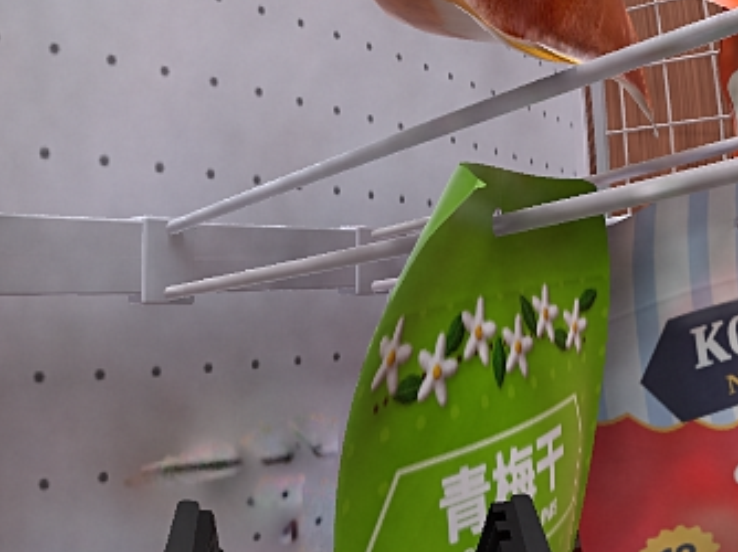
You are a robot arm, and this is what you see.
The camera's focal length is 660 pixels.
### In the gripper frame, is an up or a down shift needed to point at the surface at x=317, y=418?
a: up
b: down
b

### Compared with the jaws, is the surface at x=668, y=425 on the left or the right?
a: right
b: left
a

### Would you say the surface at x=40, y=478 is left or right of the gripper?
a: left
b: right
a

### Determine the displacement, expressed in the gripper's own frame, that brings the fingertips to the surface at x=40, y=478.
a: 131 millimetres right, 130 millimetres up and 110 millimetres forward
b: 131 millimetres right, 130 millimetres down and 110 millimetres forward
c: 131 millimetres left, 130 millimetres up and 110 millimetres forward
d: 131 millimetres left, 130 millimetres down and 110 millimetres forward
d

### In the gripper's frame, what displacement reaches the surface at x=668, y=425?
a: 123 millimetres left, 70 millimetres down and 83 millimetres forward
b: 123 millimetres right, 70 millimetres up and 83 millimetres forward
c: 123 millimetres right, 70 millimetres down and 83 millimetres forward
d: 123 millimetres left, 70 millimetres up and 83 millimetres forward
c

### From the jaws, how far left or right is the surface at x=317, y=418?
7 millimetres left

